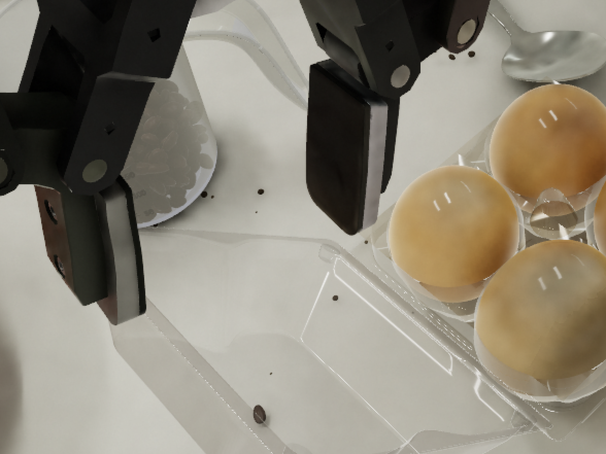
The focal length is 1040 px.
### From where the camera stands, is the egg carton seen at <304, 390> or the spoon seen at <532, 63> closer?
the egg carton

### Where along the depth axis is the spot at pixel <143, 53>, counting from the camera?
roughly 7.0 inches

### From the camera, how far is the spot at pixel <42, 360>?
roughly 16.5 inches

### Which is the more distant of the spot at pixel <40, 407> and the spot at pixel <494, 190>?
the spot at pixel <40, 407>

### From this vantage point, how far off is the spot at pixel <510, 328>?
roughly 12.2 inches

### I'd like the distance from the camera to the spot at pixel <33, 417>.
roughly 15.9 inches

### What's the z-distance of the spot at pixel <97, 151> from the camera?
roughly 7.5 inches

